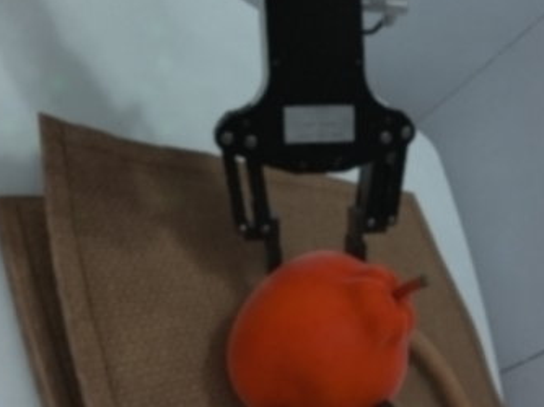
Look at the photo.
Between point <96, 38> and the orange seen at <336, 336>, the more distant from the lens is point <96, 38>.
Checking point <461, 329> against point <178, 394>, the one with less depth is point <178, 394>.
Straight-line distance, the orange seen at <336, 336> to point <105, 96>: 9 in.
Point <105, 96> appears at a camera distance of 12 in.
Between point <479, 178> and point <82, 249>, the more distant from the lens is point <479, 178>.
The distance of point <461, 329> from point <178, 394> is about 11 in.
The estimated depth of point <57, 324> from the camera is 8 in.
